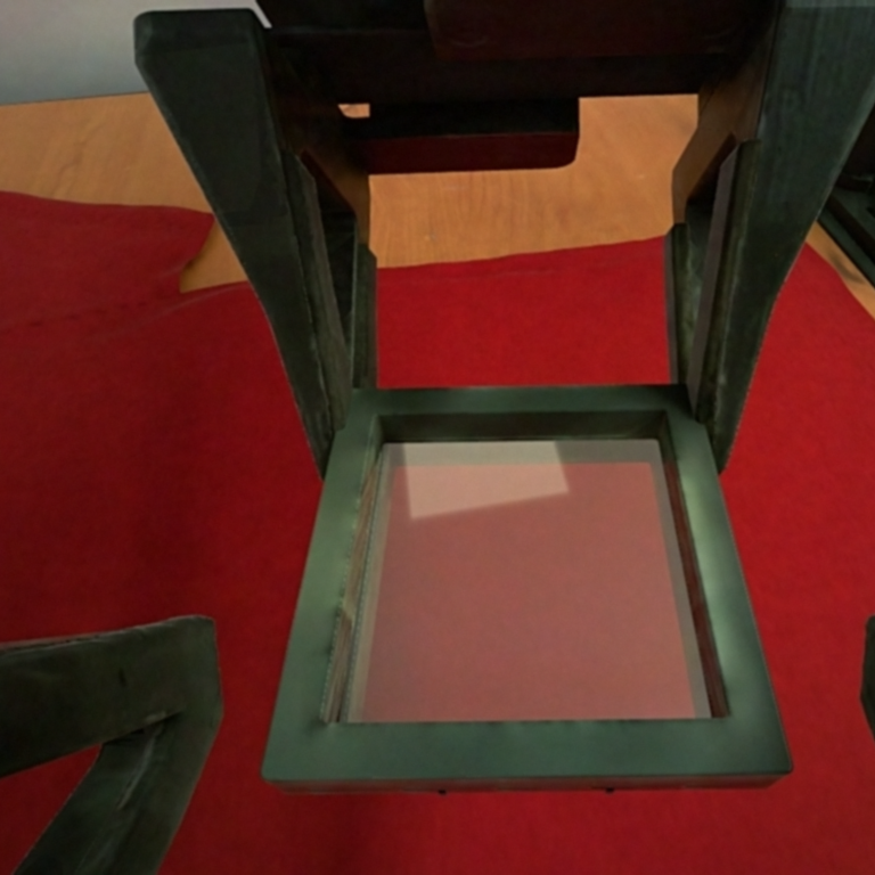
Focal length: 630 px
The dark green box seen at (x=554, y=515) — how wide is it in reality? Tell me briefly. Maybe 6.8 centimetres.
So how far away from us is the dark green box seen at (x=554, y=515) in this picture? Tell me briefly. 11.4 centimetres.
